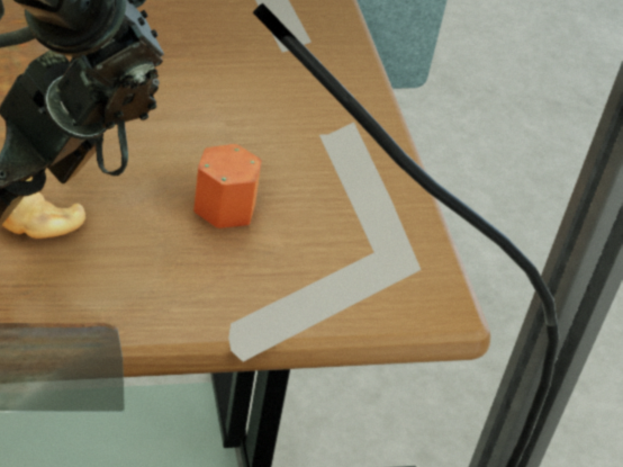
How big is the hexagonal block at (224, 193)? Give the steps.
True size ≈ 5.7 cm
Edges: (220, 228), (232, 144)
Size in the image = sqrt((232 - 220)^2 + (228 - 144)^2) = 85 px
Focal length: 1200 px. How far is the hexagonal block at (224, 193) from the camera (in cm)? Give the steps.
Distance = focal length * true size / size in the image = 1200 * 5.7 / 85 = 80.5 cm
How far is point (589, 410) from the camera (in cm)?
158.9
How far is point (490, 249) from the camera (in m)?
1.81
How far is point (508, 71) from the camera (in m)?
2.16
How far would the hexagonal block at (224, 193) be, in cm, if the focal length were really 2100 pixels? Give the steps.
Distance = focal length * true size / size in the image = 2100 * 5.7 / 85 = 140.8 cm
